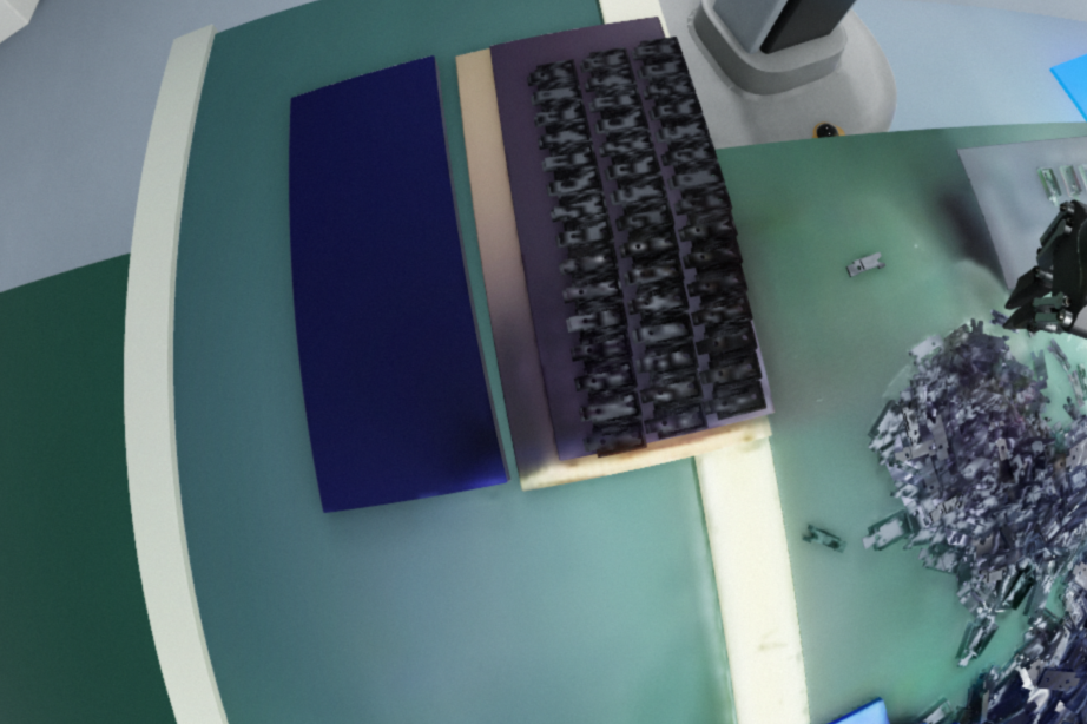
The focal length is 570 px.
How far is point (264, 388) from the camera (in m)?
0.365
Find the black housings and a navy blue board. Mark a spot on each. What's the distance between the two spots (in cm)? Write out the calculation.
Black housings: pixel (678, 119), depth ≈ 39.6 cm
Navy blue board: pixel (354, 168), depth ≈ 39.4 cm
Difference in the image plane ≈ 24.3 cm
Depth difference = 39.6 − 39.4 = 0.2 cm
Total distance = √(difference in the image plane² + depth difference²) = √(24.3² + 0.2²) = 24.3 cm
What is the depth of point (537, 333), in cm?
36.3
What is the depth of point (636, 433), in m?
0.344
